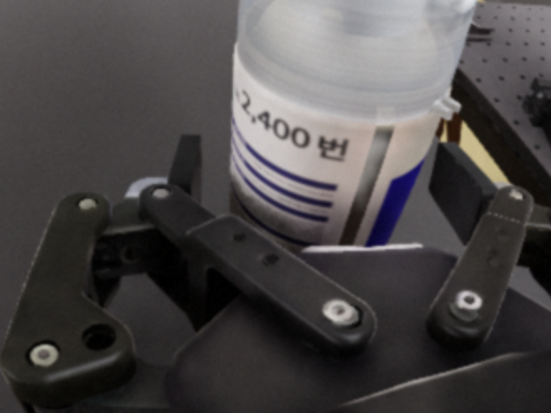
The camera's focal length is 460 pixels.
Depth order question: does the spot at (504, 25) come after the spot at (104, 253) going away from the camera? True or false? true
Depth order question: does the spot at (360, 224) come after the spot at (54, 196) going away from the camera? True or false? false
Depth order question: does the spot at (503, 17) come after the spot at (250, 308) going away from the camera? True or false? true
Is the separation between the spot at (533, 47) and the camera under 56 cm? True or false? true
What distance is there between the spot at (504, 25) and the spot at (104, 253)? around 52.0 cm
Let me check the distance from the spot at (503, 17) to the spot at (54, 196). around 52.1 cm
